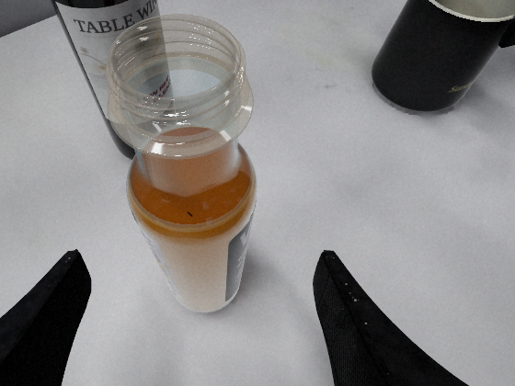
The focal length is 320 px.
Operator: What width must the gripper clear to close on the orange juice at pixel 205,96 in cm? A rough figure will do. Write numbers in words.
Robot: Five centimetres
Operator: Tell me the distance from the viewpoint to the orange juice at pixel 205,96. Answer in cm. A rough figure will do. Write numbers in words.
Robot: Seven centimetres
